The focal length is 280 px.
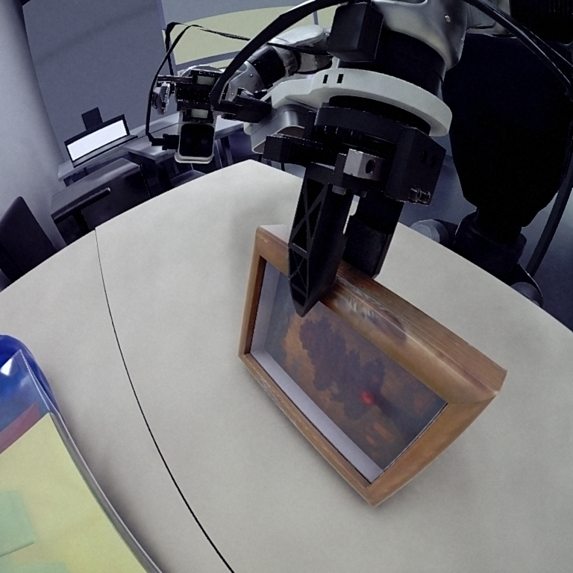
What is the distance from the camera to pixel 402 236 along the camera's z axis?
0.366m

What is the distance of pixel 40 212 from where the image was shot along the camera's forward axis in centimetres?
118.0

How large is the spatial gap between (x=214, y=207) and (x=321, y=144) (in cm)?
40.0

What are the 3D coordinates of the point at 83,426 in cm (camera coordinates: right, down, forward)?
(-20.1, 13.9, 20.8)

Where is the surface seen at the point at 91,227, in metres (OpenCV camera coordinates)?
(-0.968, -0.294, 1.159)

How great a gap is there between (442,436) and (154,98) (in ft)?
1.046

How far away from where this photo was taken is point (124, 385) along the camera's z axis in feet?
0.796

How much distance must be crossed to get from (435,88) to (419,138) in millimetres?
31

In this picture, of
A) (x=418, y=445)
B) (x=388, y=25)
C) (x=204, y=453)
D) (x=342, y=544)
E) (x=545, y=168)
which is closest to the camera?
(x=388, y=25)

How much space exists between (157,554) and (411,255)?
0.408 m

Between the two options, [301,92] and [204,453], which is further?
[204,453]

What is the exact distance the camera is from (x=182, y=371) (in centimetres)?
25.2

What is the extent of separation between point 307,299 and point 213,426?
5.87 inches

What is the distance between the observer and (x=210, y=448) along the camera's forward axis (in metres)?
0.197

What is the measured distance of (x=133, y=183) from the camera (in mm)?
1217

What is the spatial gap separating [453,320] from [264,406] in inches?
8.10

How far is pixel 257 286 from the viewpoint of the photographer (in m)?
0.197

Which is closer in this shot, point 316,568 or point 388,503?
point 316,568

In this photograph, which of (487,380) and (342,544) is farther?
(342,544)

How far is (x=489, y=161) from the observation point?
0.302 metres

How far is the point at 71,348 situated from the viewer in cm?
28.1

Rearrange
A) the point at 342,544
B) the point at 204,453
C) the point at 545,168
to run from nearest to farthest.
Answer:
the point at 342,544 < the point at 204,453 < the point at 545,168

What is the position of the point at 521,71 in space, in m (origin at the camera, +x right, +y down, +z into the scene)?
(0.264, -0.242, 0.172)
